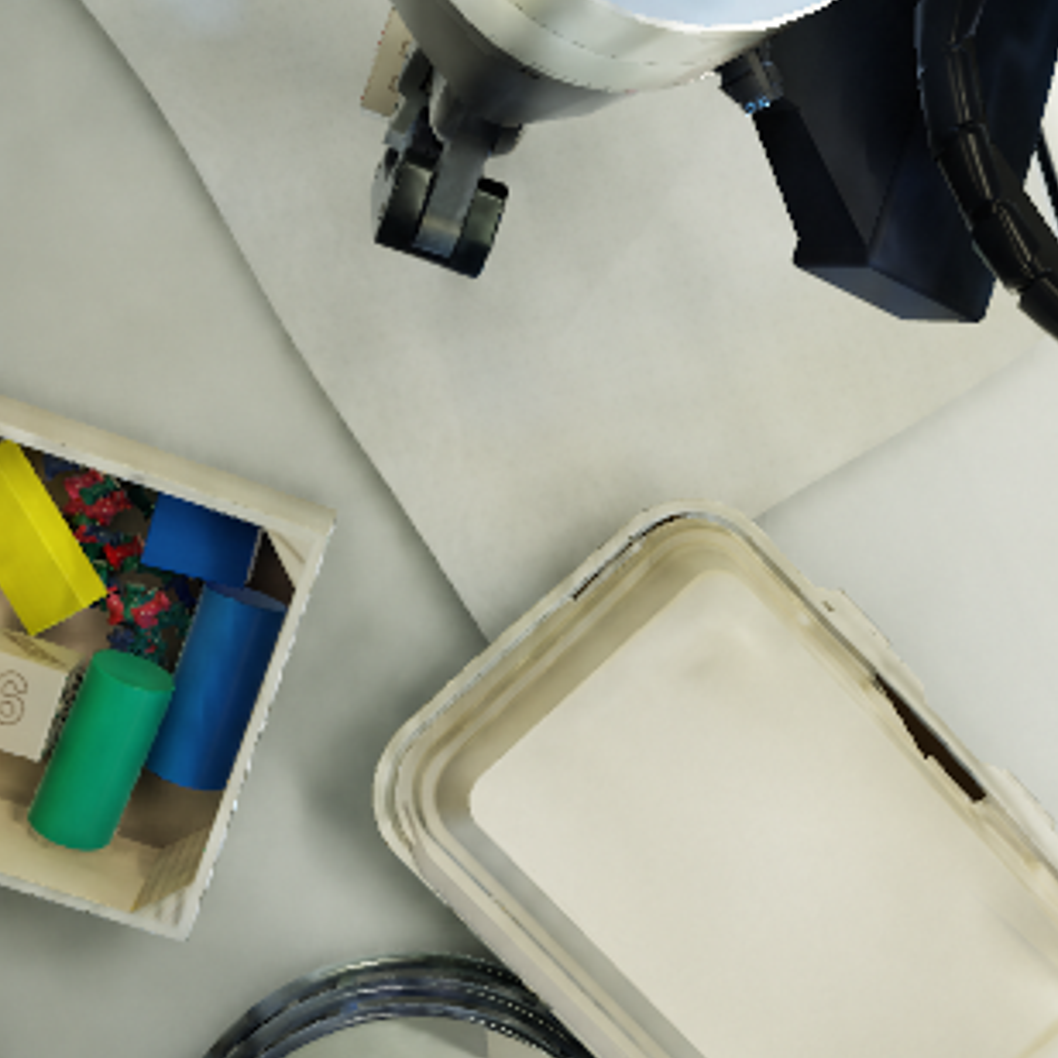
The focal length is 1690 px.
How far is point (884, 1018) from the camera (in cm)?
51.2
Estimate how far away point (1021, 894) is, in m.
0.513
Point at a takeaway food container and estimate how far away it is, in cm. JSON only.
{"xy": [812, 1021], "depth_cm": 51.0}
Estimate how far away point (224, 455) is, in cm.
55.4
